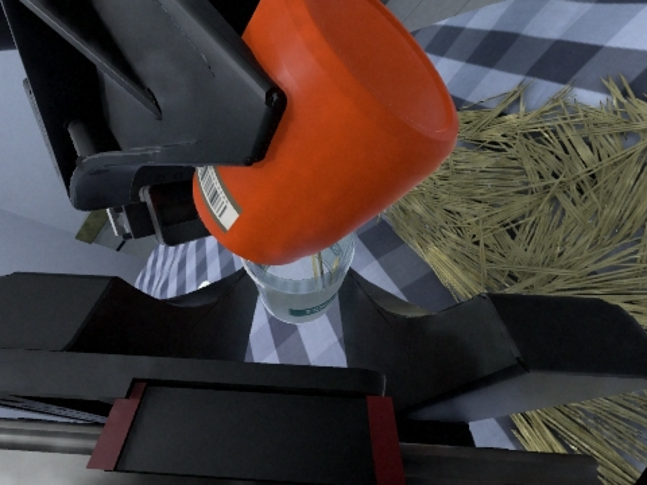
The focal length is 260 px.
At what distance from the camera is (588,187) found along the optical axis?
0.214m

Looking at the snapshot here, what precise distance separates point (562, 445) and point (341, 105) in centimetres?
24.4

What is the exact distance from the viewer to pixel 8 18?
0.179ft

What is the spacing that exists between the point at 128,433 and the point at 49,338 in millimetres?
17

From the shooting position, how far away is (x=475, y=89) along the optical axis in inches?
12.46

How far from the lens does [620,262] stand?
7.47 inches

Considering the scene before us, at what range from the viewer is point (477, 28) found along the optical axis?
13.52 inches

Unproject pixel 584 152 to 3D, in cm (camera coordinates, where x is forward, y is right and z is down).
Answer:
(22.6, 20.0, -7.0)

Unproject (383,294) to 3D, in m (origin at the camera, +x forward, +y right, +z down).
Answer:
(0.097, 0.021, 0.019)

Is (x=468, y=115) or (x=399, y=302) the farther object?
(x=468, y=115)

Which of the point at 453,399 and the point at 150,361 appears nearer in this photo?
the point at 150,361

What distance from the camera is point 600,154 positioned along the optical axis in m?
0.221

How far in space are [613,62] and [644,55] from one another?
0.052ft

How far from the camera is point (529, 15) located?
12.00 inches

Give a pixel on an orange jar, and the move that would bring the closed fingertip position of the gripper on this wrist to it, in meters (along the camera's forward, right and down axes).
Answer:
(376, 86), offset (-0.108, 0.023, -0.031)

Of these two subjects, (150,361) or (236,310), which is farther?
(236,310)

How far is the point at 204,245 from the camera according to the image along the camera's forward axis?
21.03 inches

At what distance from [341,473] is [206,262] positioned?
0.530 meters
